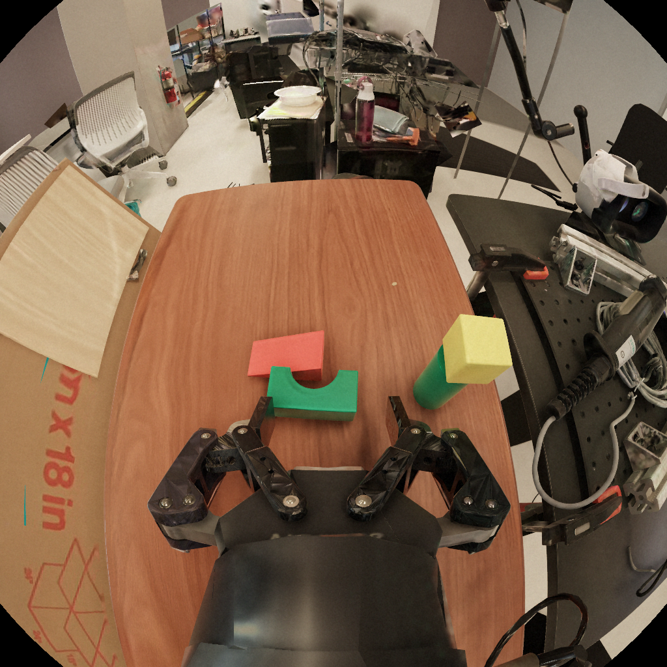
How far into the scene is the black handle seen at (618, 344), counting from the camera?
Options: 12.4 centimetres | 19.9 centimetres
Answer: 19.9 centimetres
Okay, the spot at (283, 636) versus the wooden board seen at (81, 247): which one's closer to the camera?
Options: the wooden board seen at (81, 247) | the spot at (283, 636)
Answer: the spot at (283, 636)
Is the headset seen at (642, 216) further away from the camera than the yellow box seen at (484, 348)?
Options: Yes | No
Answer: Yes
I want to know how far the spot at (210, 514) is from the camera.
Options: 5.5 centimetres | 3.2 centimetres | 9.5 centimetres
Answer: 9.5 centimetres
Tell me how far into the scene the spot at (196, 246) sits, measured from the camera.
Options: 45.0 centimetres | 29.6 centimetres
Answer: 29.6 centimetres
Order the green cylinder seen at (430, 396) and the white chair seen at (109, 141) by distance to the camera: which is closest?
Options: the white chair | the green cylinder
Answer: the green cylinder
